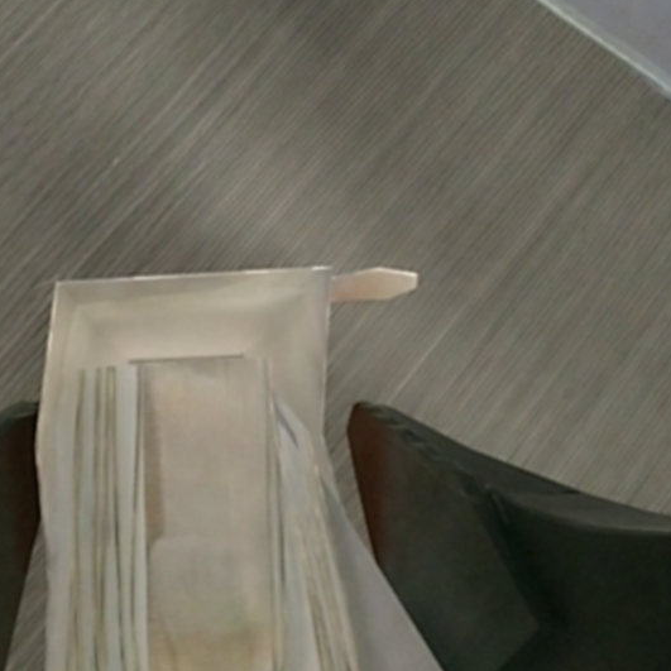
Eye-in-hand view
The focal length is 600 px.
How far would I have to move to get from pixel (279, 0) to pixel (614, 63) in a straight line, in cm?
=> 15.2
How far would I have to move to get from pixel (319, 249) to the beige coffee filters seen at (202, 610) in a straight line, in cm?
=> 16.3
How far would I have to move to get from pixel (295, 110) to pixel (10, 225) in a straight line, in cm?
=> 13.3
How far would I have to move to get from pixel (420, 9) to pixel (77, 144) in a straight line, in cm?
=> 16.7
Assess if pixel (614, 63) is at a larger distance from the camera than the beige coffee filters seen at (202, 610).
=> Yes
Is the separation between pixel (279, 0) and the camera under 15cm?
=> No
Find the distance between pixel (10, 225) and the camera. In cm, please.
=> 22.9
